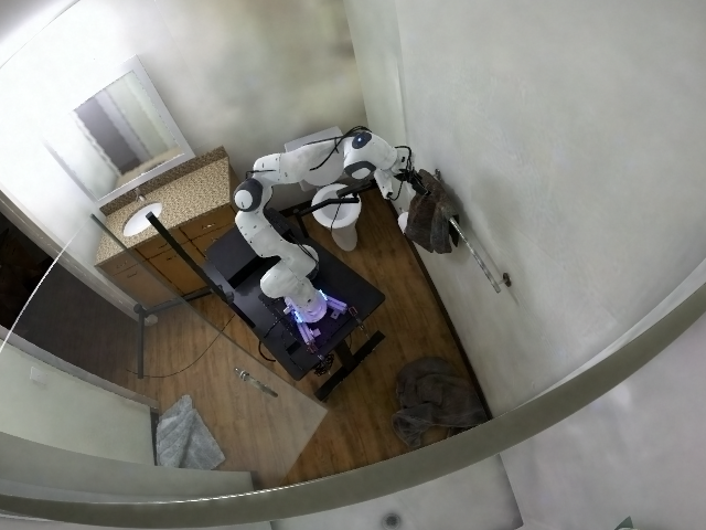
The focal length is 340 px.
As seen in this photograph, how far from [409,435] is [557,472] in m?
1.013

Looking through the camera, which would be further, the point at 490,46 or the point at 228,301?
the point at 228,301

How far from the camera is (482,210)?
117.9 cm

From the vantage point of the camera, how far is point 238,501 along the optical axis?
0.186 metres

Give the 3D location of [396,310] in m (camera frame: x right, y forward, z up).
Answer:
(0.313, 2.367, -0.326)

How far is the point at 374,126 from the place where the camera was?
2347mm

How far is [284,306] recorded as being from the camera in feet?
5.203

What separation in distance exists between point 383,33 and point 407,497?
2533 mm

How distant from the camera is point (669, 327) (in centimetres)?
19.4

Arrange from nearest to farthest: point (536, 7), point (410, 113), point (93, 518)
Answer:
point (93, 518), point (536, 7), point (410, 113)

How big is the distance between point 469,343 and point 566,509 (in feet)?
3.611

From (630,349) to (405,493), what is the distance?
77.41 inches

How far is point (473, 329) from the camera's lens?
5.619 feet

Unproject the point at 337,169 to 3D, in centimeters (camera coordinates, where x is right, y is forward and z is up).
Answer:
(-11.9, 250.8, 73.5)

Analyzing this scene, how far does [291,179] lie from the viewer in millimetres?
1108

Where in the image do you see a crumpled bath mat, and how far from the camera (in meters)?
(457, 401), 1.871 meters

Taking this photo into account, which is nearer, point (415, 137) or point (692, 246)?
point (692, 246)

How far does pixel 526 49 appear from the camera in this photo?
588mm
